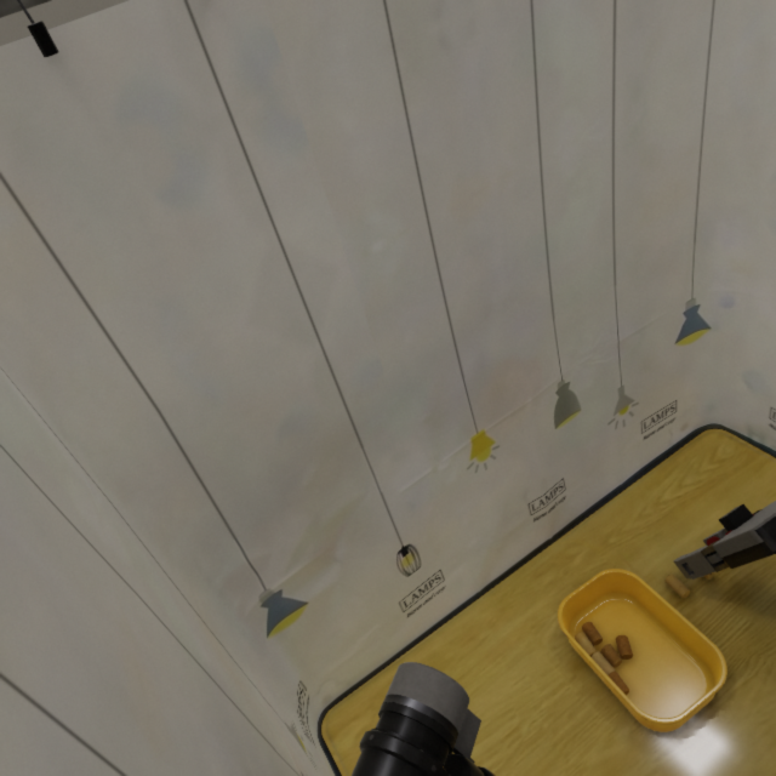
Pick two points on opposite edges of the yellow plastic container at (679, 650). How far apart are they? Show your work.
True size ≈ 17.3 cm
Edge pixels: (602, 680), (680, 612)
Size in the image = √((680 - 602)² + (680 - 612)²) = 103 px
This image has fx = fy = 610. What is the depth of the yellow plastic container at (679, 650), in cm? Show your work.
Depth = focal length · true size / size in the image = 610 · 17.3 / 103 = 102.5 cm
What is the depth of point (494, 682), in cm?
104.8
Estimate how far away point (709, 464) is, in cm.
126.6
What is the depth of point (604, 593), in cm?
110.2
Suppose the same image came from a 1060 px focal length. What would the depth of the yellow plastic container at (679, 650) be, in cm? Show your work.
Depth = focal length · true size / size in the image = 1060 · 17.3 / 103 = 178.0 cm
